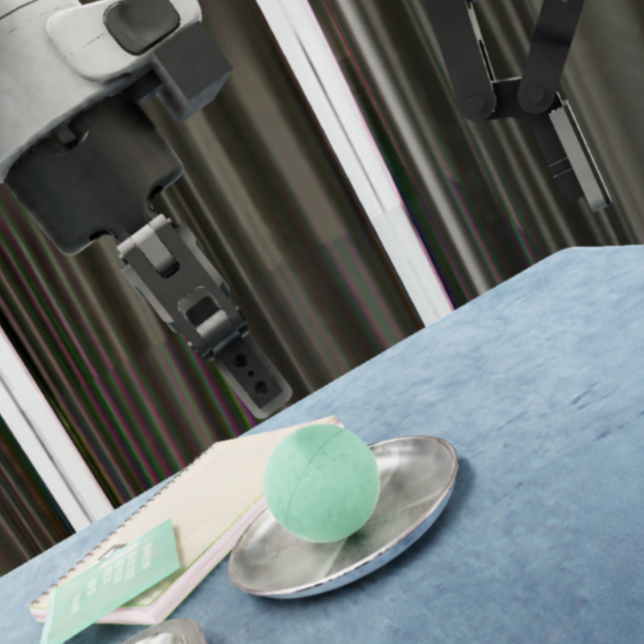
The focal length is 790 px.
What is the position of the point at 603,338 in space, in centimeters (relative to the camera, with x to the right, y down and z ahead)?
(17.9, 1.1, 50.8)

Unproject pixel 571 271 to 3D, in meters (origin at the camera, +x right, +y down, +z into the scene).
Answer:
(0.211, -0.043, 0.674)

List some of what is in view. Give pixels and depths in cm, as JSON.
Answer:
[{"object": "green packet", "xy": [92, 587], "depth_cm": 48.4}, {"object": "green ball", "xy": [299, 490], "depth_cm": 39.7}]

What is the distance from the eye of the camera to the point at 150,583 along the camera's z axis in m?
0.454

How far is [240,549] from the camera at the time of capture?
44.9 cm

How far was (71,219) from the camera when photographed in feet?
1.190

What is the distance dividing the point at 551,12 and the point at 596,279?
15.97 inches

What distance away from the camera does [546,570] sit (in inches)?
12.54

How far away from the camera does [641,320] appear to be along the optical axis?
0.505 meters

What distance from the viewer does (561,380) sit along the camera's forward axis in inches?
18.92

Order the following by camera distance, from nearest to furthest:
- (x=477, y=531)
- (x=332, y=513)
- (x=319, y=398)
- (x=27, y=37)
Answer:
(x=27, y=37) < (x=477, y=531) < (x=332, y=513) < (x=319, y=398)

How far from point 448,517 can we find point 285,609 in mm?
93

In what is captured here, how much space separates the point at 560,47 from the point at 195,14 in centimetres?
18.0

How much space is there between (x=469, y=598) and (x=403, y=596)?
1.40 inches

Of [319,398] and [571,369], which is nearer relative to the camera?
[571,369]

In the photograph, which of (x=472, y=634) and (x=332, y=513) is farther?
(x=332, y=513)

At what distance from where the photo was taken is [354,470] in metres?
0.402

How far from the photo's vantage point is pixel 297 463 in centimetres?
40.2
